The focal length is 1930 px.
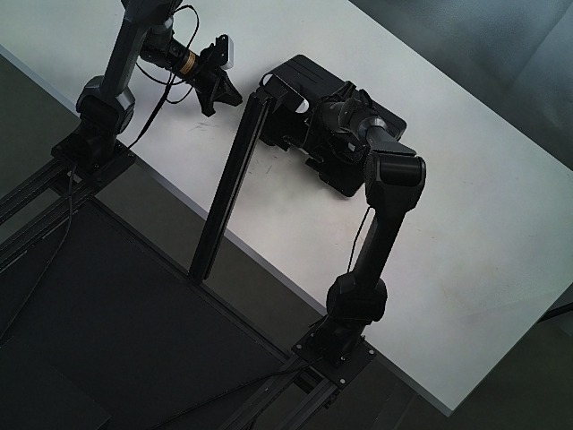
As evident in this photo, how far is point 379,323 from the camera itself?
3.681 m

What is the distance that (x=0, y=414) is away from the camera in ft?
10.822

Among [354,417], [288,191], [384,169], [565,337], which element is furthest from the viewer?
[565,337]

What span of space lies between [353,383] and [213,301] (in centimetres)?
92.2

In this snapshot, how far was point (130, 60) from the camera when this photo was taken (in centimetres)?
351.5

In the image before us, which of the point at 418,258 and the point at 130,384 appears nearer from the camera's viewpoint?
the point at 130,384

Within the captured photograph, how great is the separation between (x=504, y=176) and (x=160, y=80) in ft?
2.415

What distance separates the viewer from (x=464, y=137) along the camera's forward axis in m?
4.033

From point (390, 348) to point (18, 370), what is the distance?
0.724 m

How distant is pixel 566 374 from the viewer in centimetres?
468.2

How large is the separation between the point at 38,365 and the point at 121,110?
1.694ft

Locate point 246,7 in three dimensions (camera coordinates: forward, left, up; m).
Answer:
(4.094, 0.084, 0.439)

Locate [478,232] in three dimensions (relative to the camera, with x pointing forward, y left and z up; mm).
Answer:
(3886, -386, -35)

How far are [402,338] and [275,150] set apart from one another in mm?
479

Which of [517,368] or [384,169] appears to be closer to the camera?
[384,169]

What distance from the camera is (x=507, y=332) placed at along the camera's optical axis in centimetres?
375.0

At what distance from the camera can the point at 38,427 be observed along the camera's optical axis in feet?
10.828

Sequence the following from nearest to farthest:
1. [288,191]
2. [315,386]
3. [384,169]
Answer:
1. [384,169]
2. [315,386]
3. [288,191]

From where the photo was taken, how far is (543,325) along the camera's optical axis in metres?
4.756

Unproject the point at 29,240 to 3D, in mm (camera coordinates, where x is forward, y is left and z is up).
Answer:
(3599, 477, -47)

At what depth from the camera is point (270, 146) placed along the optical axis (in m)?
3.861

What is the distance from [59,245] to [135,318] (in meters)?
0.206
